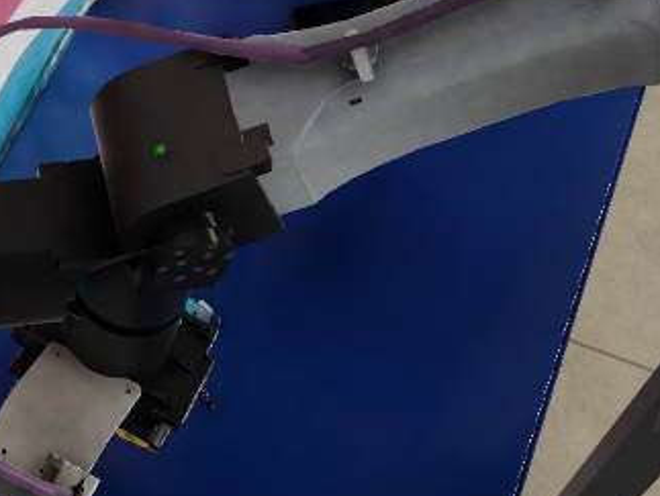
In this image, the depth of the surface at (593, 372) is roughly 172.0 cm.
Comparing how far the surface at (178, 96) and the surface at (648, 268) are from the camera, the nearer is the surface at (178, 96).
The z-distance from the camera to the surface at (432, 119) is 56.0 cm.
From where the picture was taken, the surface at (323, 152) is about 55.2 cm away.
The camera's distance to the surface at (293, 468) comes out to 88.3 cm.
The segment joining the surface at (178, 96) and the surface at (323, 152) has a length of 6.3 cm.
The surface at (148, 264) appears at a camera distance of 56.6 cm.
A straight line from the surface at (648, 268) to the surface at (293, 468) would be 100.7 cm long.
